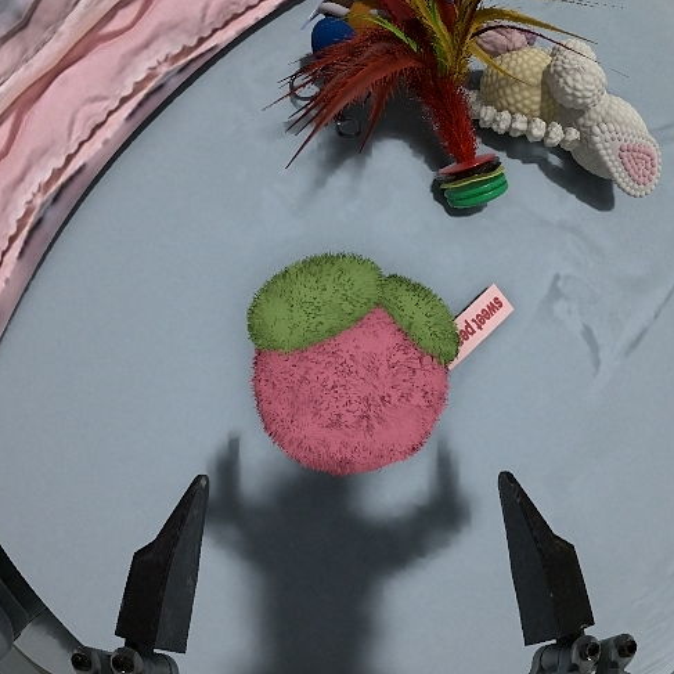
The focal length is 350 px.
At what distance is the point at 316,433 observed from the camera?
13.9cm

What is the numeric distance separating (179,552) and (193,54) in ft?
0.879

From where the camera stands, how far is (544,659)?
54mm

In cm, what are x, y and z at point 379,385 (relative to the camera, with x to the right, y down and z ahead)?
(1.7, 1.9, 13.6)

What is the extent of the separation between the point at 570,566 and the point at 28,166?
1.053 feet

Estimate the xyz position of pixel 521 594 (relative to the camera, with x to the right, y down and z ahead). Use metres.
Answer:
(0.055, 0.078, 0.075)

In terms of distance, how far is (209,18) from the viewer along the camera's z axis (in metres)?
0.152

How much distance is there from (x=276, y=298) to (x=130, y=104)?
0.557 feet

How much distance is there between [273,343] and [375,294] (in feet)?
0.151

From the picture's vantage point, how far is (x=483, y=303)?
163 millimetres

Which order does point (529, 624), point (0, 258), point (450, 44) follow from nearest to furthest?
1. point (529, 624)
2. point (450, 44)
3. point (0, 258)

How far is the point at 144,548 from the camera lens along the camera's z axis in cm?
7.4

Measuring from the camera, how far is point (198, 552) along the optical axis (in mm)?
89

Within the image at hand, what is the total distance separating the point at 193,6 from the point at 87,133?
0.358 ft

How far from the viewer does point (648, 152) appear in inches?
4.57

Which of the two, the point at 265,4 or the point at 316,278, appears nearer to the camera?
the point at 316,278

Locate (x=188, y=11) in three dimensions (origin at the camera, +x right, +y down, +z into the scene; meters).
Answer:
(-0.098, -0.212, 0.142)

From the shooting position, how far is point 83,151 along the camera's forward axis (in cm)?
15.7

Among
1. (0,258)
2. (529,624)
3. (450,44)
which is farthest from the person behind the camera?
(0,258)

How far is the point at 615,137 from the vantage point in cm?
11.4

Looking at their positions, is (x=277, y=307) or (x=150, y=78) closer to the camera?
(x=277, y=307)

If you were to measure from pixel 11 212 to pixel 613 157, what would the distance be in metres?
0.353

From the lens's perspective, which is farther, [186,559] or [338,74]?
[338,74]
